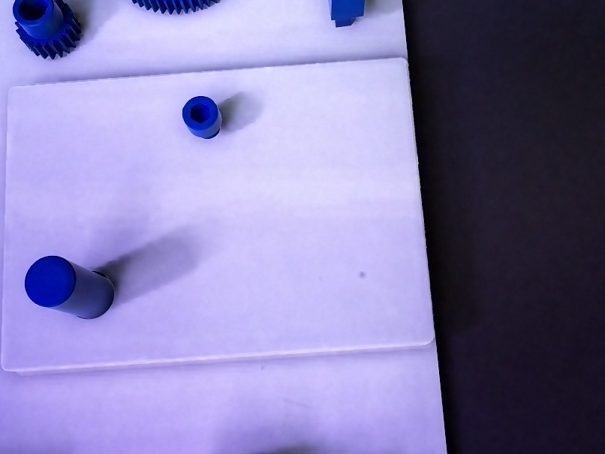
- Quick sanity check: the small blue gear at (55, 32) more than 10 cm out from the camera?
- yes
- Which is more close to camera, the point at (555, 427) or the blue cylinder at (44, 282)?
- Pretty sure it's the blue cylinder at (44, 282).
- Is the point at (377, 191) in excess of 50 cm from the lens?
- no
